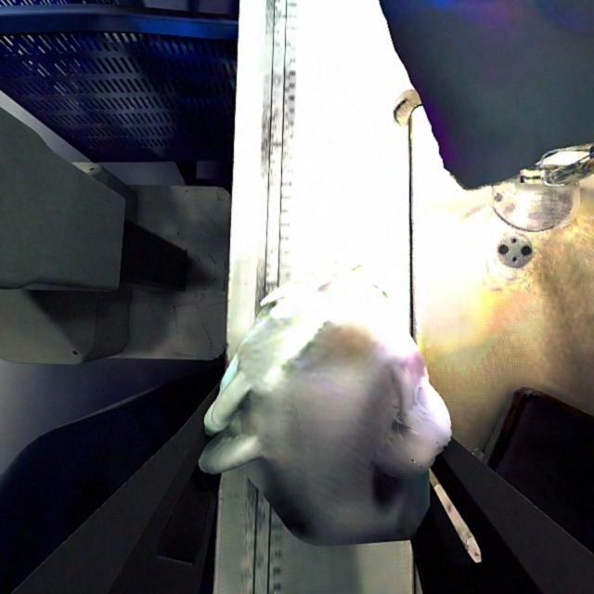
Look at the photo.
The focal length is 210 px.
From this vantage point, how far off is the blue crate at x=138, y=94? In cm, please. A rough figure will do.
41 cm.
From this vantage point, how far off is the spot at pixel x=23, y=267? In cm, please. A rough figure will do.
23 cm.
From this vantage point, how far off is the spot at pixel x=339, y=24? In cm, please. A rough figure will do.
16 cm.
From this vantage point, how far off is the spot at pixel x=358, y=157? In cm, please. A rough figure will do.
15 cm.
From this vantage point, how far off is the spot at pixel x=399, y=521? In cm, please. A rough figure will do.
8 cm.
